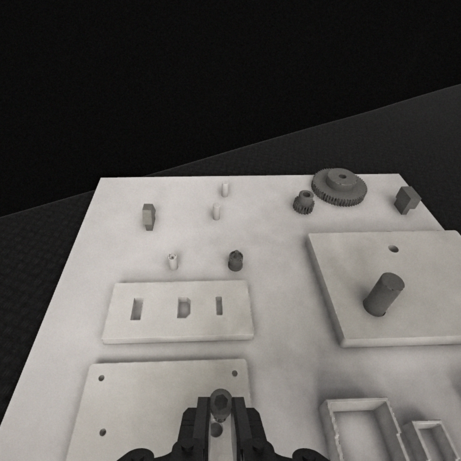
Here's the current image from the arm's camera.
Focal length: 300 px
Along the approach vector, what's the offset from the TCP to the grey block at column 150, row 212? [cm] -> approx. 13 centimetres
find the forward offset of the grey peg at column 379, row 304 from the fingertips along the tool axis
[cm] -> approx. 6 centimetres
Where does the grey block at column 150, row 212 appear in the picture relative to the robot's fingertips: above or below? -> above
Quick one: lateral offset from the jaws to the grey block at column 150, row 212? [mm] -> left by 68 millimetres
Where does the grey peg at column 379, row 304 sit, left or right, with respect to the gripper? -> right
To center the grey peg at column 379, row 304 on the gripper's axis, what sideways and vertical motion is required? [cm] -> right by 12 centimetres; up by 5 centimetres
